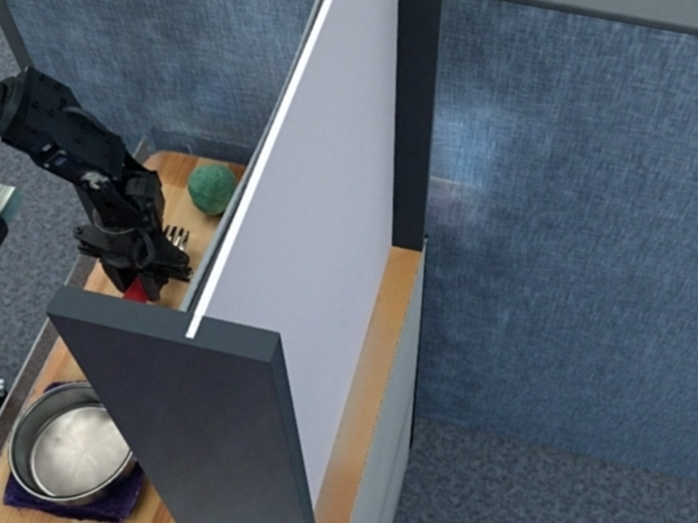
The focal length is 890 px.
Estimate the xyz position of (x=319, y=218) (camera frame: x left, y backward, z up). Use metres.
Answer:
(0.016, -0.501, 0.024)

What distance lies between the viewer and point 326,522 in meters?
0.702

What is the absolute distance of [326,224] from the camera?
524 mm

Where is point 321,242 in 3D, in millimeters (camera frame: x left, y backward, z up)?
(16, -520, 11)

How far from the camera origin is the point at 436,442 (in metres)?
1.369

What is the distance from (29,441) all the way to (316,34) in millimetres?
473

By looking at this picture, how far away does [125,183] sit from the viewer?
0.683 m

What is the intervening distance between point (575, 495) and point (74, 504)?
0.843m

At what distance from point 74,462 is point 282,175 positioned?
42.5cm

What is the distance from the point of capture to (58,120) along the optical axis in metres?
0.626

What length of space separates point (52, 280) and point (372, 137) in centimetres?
107.8

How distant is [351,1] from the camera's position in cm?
46.9

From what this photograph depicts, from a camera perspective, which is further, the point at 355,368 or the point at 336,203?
the point at 355,368

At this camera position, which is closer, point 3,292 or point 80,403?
point 80,403

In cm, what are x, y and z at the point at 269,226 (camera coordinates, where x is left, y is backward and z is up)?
(3.5, -40.1, 1.5)

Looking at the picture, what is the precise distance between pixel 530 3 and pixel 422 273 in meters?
0.300

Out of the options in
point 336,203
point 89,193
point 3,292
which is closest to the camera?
point 336,203

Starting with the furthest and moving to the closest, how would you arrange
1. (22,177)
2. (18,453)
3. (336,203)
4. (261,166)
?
1. (22,177)
2. (18,453)
3. (336,203)
4. (261,166)

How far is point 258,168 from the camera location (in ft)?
1.224

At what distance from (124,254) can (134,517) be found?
211 mm

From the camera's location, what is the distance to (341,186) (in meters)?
0.545

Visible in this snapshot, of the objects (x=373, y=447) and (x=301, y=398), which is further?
(x=373, y=447)

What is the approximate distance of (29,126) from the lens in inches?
24.13
